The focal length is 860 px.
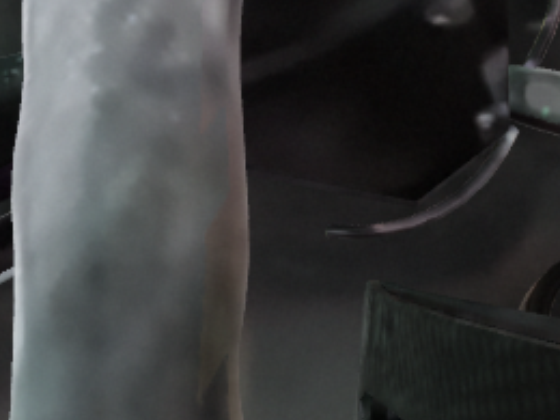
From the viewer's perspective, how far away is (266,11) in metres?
0.186

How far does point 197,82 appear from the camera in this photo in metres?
0.105

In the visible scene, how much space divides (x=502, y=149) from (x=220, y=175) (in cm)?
8.7

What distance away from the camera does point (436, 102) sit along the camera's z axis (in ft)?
0.581

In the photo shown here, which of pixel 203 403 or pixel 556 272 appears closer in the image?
pixel 203 403

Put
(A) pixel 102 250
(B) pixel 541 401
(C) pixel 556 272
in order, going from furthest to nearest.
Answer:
(C) pixel 556 272 → (A) pixel 102 250 → (B) pixel 541 401

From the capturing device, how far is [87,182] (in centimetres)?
9.8

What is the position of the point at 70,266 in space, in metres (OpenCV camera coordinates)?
(-0.024, 0.006, 0.096)

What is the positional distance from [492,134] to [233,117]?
78mm

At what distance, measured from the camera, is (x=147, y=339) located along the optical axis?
9.4 cm

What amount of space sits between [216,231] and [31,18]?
1.50 inches

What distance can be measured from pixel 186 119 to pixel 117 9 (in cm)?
1.7

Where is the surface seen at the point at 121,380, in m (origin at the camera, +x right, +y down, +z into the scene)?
(-0.017, 0.018, 0.092)

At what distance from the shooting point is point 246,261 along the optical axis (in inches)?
4.26

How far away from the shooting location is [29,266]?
101 mm

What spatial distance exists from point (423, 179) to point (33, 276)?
93 mm

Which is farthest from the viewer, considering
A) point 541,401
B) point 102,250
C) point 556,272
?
point 556,272

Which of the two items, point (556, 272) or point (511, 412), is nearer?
point (511, 412)

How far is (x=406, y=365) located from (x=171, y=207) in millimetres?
41

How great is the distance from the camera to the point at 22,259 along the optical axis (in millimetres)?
102

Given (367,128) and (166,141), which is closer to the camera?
(166,141)

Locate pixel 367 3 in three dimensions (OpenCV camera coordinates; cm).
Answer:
(1.8, -4.4, 18.5)

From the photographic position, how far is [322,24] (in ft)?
0.603
